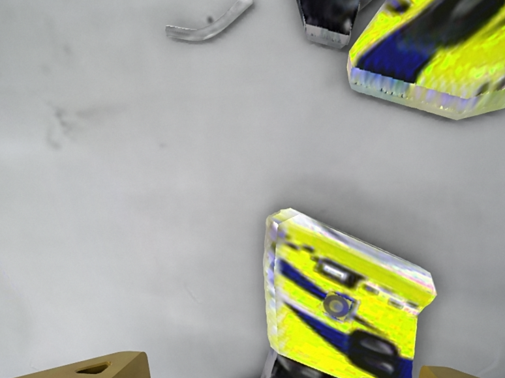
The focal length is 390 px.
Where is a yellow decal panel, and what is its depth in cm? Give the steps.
Location: (335, 302)
Endpoints: (267, 330), (412, 367)
Size in the image = √((412 − 267)² + (367 − 330)²) = 150 px
Physical size ≈ 4.4 cm
Depth = focal length × physical size ÷ size in the image = 390 × 4.4 ÷ 150 = 11.4 cm
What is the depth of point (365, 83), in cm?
9.8
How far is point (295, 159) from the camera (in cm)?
11.4
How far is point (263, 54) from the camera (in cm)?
10.7
